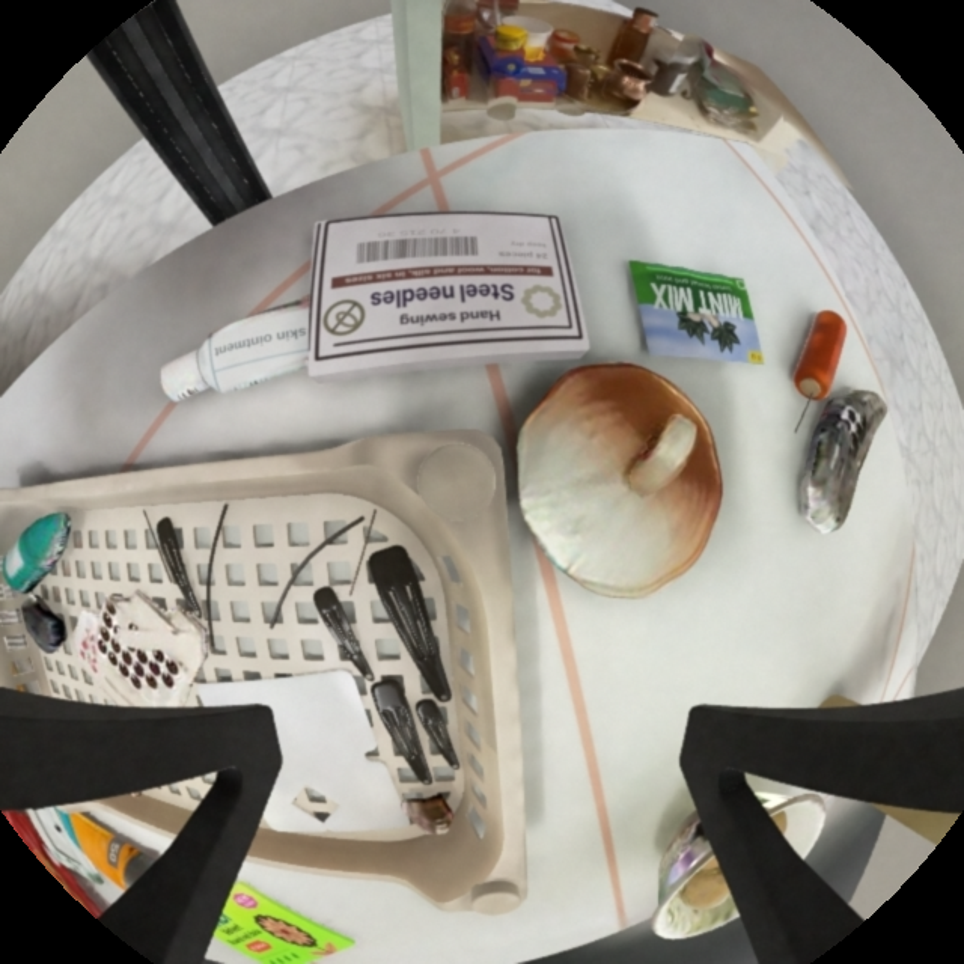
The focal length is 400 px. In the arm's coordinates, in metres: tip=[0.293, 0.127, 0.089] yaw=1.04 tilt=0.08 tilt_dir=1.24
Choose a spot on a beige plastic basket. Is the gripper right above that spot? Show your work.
Beige plastic basket: pixel (434, 491)
Where the gripper would land: (464, 632)
Gap right in the image ≈ -0.009 m
Gap up in the image ≈ 0.048 m
Image right, in the arm's axes = (cos(yaw), sin(yaw)) = (cos(1.04), sin(1.04)) = (0.506, 0.862)
Image up, in the arm's axes = (-sin(yaw), cos(yaw)) = (-0.862, 0.506)
Move = gap right * image right + gap up * image up = -0.009 * (0.506, 0.862) + 0.048 * (-0.862, 0.506) = (-0.046, 0.017) m
Goal = tip + move = (0.293, 0.127) + (-0.046, 0.017) = (0.247, 0.144) m
Distance to move = sqrt((-0.046)^2 + 0.017^2) = 0.049 m
Lined up (within 0.02 m)? 0.049 >= 0.02, so no
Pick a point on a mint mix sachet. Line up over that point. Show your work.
Mint mix sachet: pixel (720, 324)
Where the gripper would land: (464, 632)
Gap right in the image ≈ 0.110 m
Gap up in the image ≈ 0.121 m
Image right, in the arm's axes = (cos(yaw), sin(yaw)) = (cos(1.04), sin(1.04)) = (0.506, 0.862)
Image up, in the arm's axes = (-sin(yaw), cos(yaw)) = (-0.862, 0.506)
Move = gap right * image right + gap up * image up = 0.110 * (0.506, 0.862) + 0.121 * (-0.862, 0.506) = (-0.049, 0.156) m
Goal = tip + move = (0.293, 0.127) + (-0.049, 0.156) = (0.244, 0.283) m
Distance to move = sqrt((-0.049)^2 + 0.156^2) = 0.164 m
Already lined up (within 0.02 m)? 0.164 >= 0.02, so no
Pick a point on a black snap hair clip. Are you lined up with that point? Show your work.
Black snap hair clip: pixel (166, 538)
Where the gripper would land: (464, 632)
Gap right in the image ≈ -0.118 m
Gap up in the image ≈ 0.031 m
Image right, in the arm's axes = (cos(yaw), sin(yaw)) = (cos(1.04), sin(1.04)) = (0.506, 0.862)
Image up, in the arm's axes = (-sin(yaw), cos(yaw)) = (-0.862, 0.506)
Move = gap right * image right + gap up * image up = -0.118 * (0.506, 0.862) + 0.031 * (-0.862, 0.506) = (-0.086, -0.086) m
Goal = tip + move = (0.293, 0.127) + (-0.086, -0.086) = (0.207, 0.041) m
Distance to move = sqrt((-0.086)^2 + (-0.086)^2) = 0.122 m
Lined up (within 0.02 m)? 0.122 >= 0.02, so no
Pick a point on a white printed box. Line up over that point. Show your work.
White printed box: pixel (503, 302)
Where the gripper would land: (464, 632)
Gap right in the image ≈ 0.013 m
Gap up in the image ≈ 0.116 m
Image right, in the arm's axes = (cos(yaw), sin(yaw)) = (cos(1.04), sin(1.04)) = (0.506, 0.862)
Image up, in the arm's axes = (-sin(yaw), cos(yaw)) = (-0.862, 0.506)
Move = gap right * image right + gap up * image up = 0.013 * (0.506, 0.862) + 0.116 * (-0.862, 0.506) = (-0.093, 0.070) m
Goal = tip + move = (0.293, 0.127) + (-0.093, 0.070) = (0.200, 0.197) m
Distance to move = sqrt((-0.093)^2 + 0.070^2) = 0.116 m
Already lined up (within 0.02 m)? 0.116 >= 0.02, so no
